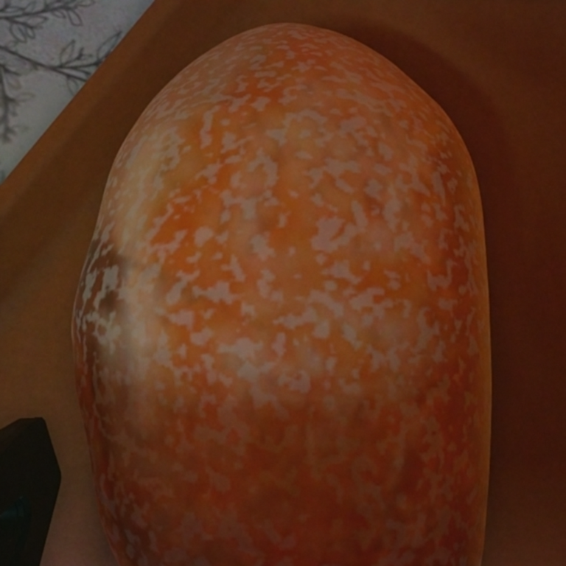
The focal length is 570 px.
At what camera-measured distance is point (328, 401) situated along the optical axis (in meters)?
0.069

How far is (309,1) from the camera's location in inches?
5.52

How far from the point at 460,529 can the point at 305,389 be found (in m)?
0.029

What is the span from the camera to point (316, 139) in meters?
0.077

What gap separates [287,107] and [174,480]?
5.1 cm

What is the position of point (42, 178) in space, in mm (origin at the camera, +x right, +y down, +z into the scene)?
(-50, -22, 120)

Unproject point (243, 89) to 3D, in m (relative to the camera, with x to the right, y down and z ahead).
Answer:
(-0.006, -0.028, 0.083)

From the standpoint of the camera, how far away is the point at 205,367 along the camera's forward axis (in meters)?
0.071

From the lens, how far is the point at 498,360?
0.390 feet

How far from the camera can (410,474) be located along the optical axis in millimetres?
71

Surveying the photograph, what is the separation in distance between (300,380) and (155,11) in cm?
9.7

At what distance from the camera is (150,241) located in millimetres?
76

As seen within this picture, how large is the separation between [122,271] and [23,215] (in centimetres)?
5.5

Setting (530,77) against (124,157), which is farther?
(530,77)

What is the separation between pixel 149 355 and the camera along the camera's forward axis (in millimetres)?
73

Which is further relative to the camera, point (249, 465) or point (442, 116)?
point (442, 116)

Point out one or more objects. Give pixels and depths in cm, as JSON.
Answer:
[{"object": "oval bread", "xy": [289, 245], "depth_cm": 7.1}]

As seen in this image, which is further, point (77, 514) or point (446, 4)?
point (446, 4)
